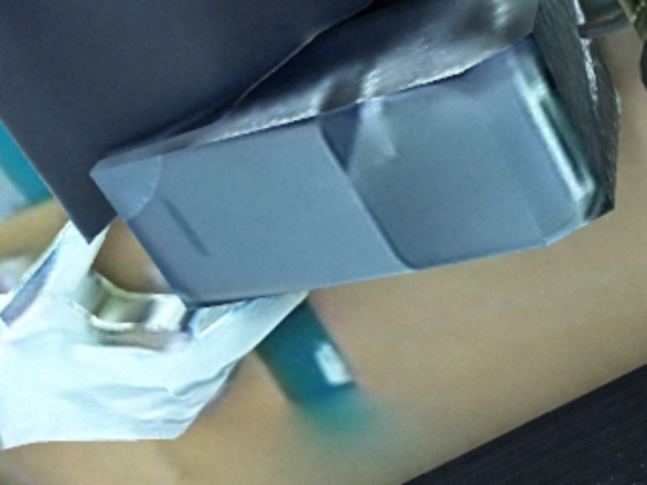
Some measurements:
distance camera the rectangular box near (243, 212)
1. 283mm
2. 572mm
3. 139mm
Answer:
1
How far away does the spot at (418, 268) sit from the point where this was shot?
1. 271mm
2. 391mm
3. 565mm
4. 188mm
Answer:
1
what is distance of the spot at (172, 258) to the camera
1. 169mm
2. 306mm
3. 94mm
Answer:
2
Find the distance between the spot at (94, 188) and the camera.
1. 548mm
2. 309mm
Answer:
2
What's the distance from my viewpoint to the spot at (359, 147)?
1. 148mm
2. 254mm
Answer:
2
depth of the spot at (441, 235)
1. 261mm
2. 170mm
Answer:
1
